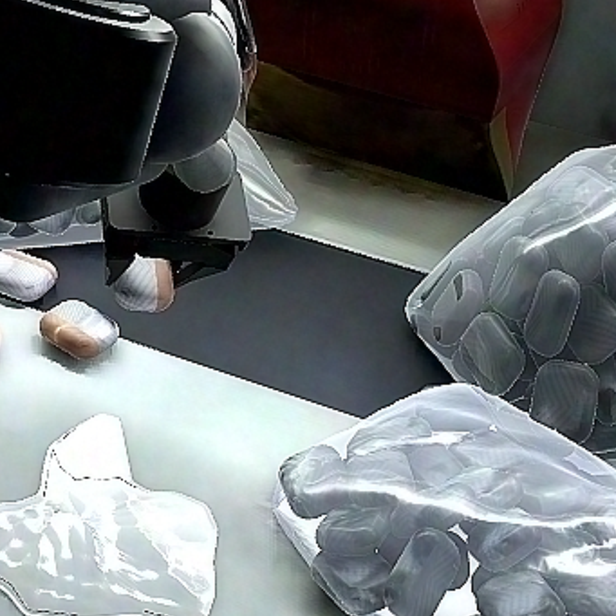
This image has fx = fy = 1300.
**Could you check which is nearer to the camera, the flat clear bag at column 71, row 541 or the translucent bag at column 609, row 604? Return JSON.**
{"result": "translucent bag"}

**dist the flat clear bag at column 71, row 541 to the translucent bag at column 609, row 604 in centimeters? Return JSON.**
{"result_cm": 35.8}

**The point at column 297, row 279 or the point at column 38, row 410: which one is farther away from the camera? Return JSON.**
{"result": "point at column 297, row 279"}

